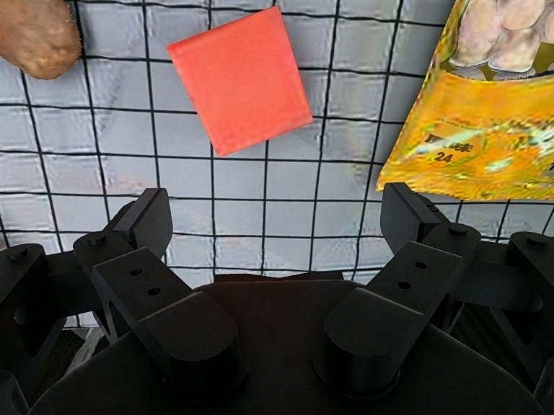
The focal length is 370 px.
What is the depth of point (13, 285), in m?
0.084
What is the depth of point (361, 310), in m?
0.063
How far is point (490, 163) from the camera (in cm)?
29.6
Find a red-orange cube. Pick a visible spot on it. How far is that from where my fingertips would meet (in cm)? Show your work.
Where the fingertips would meet: pixel (276, 201), depth ≈ 15.3 cm
Red-orange cube: pixel (234, 93), depth ≈ 22.9 cm
Forward = object depth − fingertip depth = 22.9 − 15.3 = 7.6 cm
Right of the fingertips ≈ -2.6 cm
Down from the fingertips ≈ -6.9 cm
Total distance = √(forward² + right² + down²) = √(7.6² + (-2.6)² + (-6.9)²) = 10.6 cm
